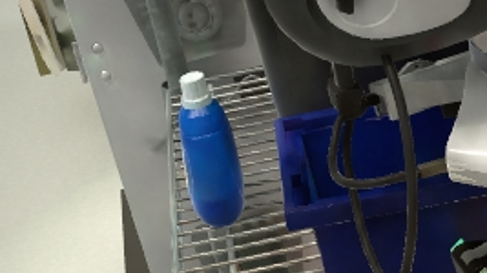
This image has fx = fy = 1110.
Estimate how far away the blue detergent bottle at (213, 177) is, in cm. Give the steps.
True size ≈ 10.2 cm
Edge pixels: (200, 109), (224, 227)
Apparent size = √((224 − 200)² + (227 − 109)²) = 120 px
Depth = focal length × true size ÷ apparent size = 1110 × 10.2 ÷ 120 = 94.3 cm
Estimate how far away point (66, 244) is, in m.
2.388
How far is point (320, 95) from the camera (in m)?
0.791
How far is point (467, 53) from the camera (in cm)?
63.7
